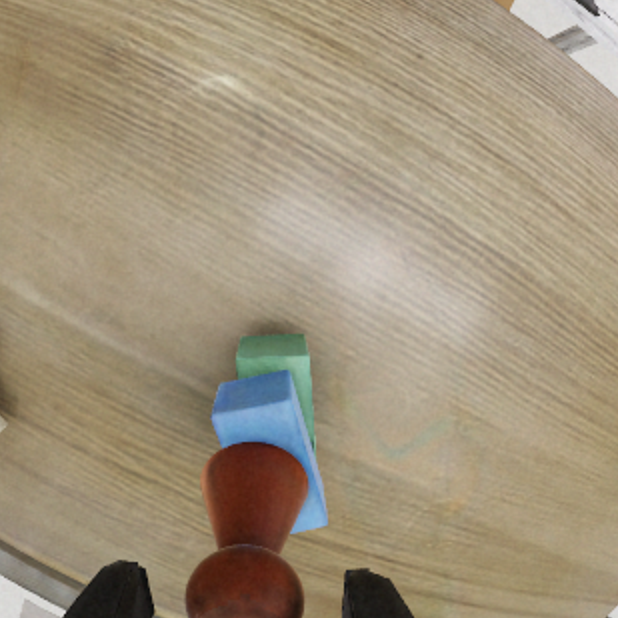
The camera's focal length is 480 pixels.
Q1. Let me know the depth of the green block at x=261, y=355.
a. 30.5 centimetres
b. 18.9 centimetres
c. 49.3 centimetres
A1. b

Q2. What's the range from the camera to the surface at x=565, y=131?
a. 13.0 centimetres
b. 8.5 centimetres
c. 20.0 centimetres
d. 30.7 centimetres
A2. c

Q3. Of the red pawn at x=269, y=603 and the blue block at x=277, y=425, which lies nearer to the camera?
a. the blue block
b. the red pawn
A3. b

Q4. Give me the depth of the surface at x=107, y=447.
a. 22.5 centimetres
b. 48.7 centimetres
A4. a

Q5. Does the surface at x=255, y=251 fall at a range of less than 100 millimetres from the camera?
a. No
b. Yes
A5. a

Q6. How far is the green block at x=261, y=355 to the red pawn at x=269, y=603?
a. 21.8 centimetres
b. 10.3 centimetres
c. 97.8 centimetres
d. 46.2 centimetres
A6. b

